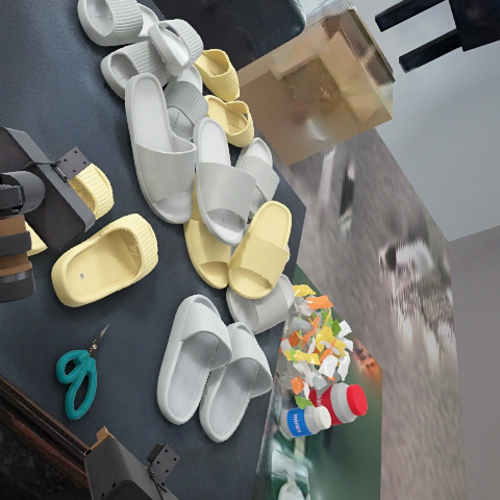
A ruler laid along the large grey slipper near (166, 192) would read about twenty-eight centimetres.
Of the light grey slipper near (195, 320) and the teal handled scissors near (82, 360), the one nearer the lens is the teal handled scissors.
